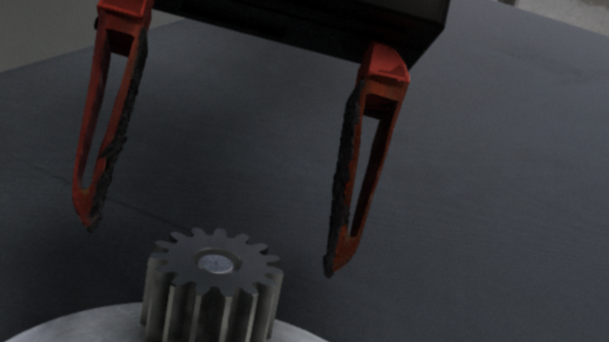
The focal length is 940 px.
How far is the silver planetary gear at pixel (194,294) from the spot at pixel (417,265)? 13.4 centimeters
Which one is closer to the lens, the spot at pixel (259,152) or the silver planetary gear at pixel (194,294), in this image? The silver planetary gear at pixel (194,294)
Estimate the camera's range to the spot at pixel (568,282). 40.2 centimeters
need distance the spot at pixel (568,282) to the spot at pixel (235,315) 17.3 centimeters
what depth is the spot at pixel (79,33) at 141.6 centimeters
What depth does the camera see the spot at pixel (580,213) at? 47.0 centimeters
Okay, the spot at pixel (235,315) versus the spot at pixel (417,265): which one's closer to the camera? The spot at pixel (235,315)
